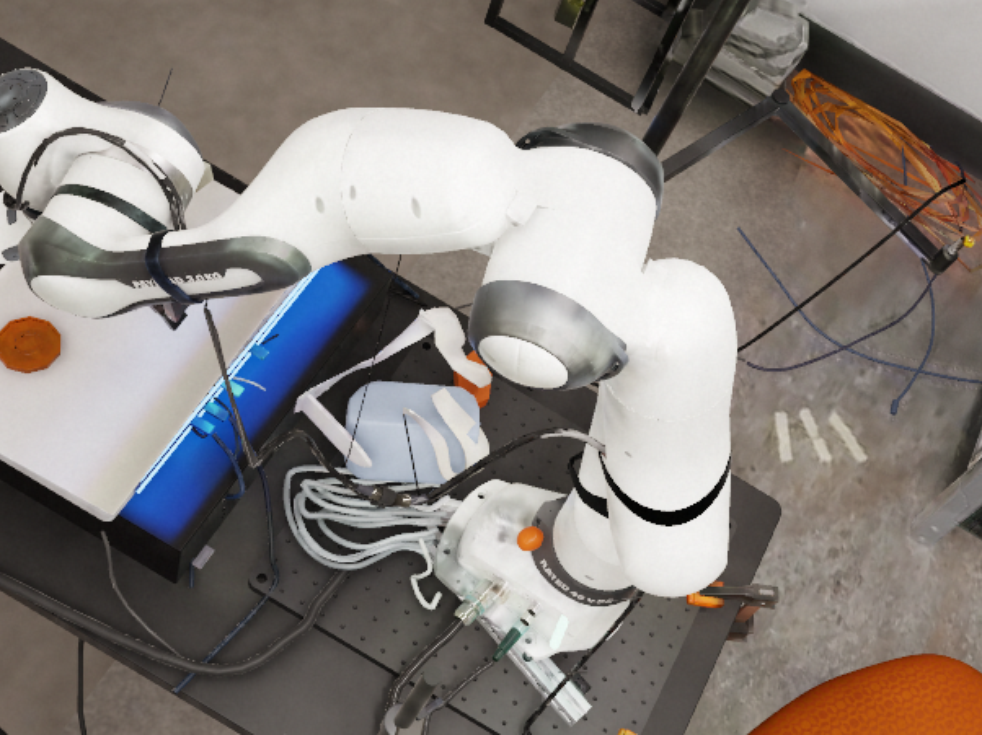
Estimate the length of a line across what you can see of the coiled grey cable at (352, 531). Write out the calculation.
Actual size ≈ 16.2 cm
Edges: (287, 516), (428, 550)
Size in pixels = √((428 − 287)² + (550 − 516)²) = 145 px
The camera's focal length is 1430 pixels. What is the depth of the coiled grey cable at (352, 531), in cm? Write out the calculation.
Depth = focal length × actual size / size in pixels = 1430 × 16.2 / 145 = 159.8 cm
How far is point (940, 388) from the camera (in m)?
2.967
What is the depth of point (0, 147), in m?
1.142
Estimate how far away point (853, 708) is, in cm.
189.9
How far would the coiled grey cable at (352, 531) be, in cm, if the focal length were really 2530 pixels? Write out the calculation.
Depth = focal length × actual size / size in pixels = 2530 × 16.2 / 145 = 282.7 cm
